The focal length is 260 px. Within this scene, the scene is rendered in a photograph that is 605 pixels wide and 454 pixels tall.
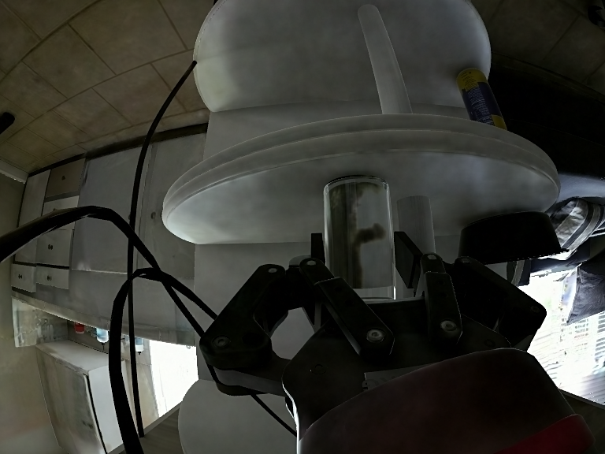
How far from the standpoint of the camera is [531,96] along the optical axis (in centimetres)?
55.5

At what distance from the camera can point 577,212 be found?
0.663m

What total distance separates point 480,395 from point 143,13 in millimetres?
872

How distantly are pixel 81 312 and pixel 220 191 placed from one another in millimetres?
1314

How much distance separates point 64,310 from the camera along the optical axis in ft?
2.944

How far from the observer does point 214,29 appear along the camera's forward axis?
0.899ft

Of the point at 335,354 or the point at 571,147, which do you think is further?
the point at 571,147

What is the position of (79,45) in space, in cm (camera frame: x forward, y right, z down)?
(46.0, -70.6, -57.4)

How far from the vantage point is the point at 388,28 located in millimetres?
277

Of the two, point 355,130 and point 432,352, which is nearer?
point 432,352

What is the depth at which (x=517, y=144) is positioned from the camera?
11.9 cm

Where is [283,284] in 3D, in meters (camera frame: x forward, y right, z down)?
(0.119, -0.009, 0.026)

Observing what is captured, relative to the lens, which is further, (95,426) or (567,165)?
(95,426)

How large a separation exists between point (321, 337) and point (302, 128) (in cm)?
10.0

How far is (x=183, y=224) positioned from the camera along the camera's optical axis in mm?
265

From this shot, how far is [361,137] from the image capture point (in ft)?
0.388

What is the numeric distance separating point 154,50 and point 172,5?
0.619ft
